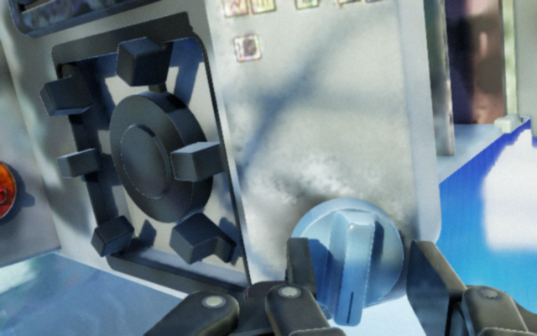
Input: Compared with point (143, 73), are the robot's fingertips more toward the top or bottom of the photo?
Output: The robot's fingertips are closer to the bottom edge than point (143, 73).
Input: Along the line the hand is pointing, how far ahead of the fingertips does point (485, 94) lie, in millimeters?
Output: 268 mm forward.
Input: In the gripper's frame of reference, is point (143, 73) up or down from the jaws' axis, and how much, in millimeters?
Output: For the arm to point straight at point (143, 73), its up/down shift in gripper coordinates is 61 mm up.
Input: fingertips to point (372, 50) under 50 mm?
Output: No.
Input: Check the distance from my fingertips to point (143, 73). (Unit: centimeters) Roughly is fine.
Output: 10 cm, roughly.
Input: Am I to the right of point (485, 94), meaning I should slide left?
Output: No.
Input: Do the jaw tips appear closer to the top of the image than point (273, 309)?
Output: Yes.
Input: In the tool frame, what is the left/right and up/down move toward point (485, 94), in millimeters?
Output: It's 153 mm right and 27 mm up in the gripper's frame.
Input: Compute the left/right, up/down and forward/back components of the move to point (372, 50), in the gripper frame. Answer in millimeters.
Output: In the gripper's frame, the offset from the fingertips to point (372, 50) is 5 mm right, 70 mm up and 13 mm forward.
